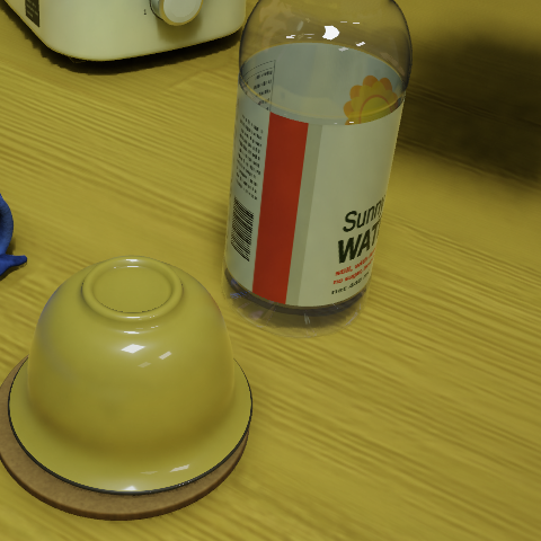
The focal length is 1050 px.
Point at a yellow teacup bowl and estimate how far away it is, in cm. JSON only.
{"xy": [92, 413], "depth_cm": 34.7}
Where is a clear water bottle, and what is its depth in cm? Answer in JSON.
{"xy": [283, 225], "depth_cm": 39.3}
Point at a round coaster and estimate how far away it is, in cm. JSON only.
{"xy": [47, 487], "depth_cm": 35.8}
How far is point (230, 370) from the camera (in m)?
0.371
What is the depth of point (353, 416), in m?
0.398
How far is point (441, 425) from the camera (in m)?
0.397
